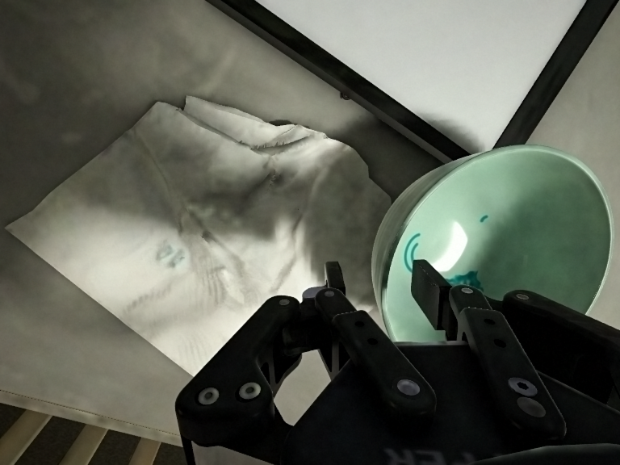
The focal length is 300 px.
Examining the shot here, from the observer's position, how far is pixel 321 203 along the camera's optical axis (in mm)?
207

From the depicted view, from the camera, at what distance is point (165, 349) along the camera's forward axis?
228 millimetres

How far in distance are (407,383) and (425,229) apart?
0.597 feet

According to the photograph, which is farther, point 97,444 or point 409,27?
point 97,444

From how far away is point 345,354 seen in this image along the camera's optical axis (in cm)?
9.8

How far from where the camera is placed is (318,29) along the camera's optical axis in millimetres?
178

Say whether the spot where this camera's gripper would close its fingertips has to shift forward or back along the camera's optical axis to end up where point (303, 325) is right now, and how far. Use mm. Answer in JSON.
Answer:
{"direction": "back", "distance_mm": 55}

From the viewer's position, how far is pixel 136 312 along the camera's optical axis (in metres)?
0.216

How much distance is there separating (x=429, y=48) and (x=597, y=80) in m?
0.154

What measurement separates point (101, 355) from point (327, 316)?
0.209 metres

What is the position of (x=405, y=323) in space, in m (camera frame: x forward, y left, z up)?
(0.219, -0.071, -0.067)

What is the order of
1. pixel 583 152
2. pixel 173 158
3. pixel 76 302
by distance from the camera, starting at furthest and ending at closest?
pixel 583 152 → pixel 76 302 → pixel 173 158

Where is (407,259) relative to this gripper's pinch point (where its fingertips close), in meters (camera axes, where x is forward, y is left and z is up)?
(0.066, -0.040, 0.002)

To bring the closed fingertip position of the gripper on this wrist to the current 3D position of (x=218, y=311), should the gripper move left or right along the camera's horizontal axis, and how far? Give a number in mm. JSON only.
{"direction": "left", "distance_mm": 103}

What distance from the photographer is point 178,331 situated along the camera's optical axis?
0.728 feet

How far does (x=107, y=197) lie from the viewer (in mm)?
195

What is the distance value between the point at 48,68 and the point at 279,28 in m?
0.136

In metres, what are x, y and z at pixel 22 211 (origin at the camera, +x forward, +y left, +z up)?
(0.189, 0.184, 0.014)

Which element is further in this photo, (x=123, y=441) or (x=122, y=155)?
(x=123, y=441)

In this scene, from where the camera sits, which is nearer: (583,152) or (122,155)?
(122,155)

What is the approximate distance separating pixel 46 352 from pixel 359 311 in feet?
0.805

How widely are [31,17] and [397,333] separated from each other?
11.20 inches

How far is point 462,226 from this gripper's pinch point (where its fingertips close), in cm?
11.2

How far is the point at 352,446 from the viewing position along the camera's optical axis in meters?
0.062

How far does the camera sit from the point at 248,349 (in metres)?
0.089

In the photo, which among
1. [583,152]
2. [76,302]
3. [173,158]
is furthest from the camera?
[583,152]

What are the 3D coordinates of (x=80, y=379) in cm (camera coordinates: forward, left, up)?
(22.5, 17.4, -11.1)
